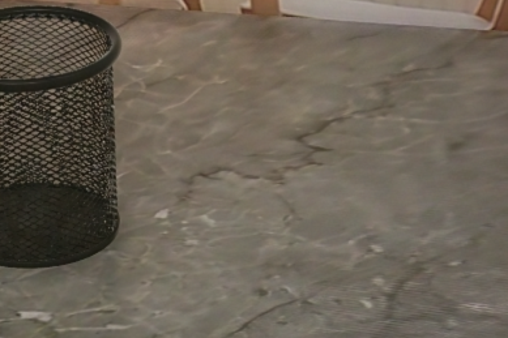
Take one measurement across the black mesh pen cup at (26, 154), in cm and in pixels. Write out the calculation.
Actual span ≈ 12.8 cm
Edges: (26, 5), (26, 268)
Apparent span = 268 - 5 = 263 px
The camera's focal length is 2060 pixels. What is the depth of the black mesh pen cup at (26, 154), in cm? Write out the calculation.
Depth = focal length * actual span / apparent span = 2060 * 12.8 / 263 = 100.3 cm
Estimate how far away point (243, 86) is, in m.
1.134
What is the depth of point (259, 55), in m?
1.172
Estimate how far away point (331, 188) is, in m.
1.020
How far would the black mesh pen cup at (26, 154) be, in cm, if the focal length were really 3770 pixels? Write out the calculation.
Depth = focal length * actual span / apparent span = 3770 * 12.8 / 263 = 183.5 cm
